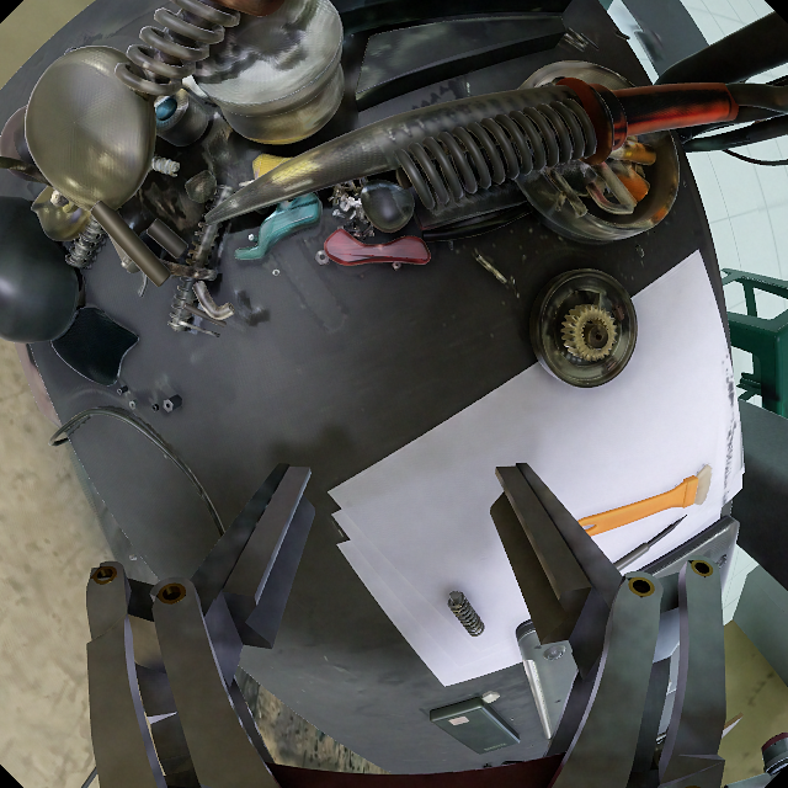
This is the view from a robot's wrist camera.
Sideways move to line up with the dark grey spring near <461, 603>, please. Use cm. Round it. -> Right by 4 cm.
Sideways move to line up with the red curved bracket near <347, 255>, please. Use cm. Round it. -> Left by 3 cm.
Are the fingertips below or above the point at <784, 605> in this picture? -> Above.
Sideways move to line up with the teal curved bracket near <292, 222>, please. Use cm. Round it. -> Left by 5 cm.
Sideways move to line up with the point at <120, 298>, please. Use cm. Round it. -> Left by 18 cm.
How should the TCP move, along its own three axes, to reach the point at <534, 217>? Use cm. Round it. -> Right by 8 cm; up by 11 cm; forward by 8 cm.
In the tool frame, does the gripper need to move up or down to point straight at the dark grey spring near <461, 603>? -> Down.
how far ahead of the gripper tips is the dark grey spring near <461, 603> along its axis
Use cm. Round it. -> 6 cm.
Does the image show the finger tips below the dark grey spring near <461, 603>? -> No.
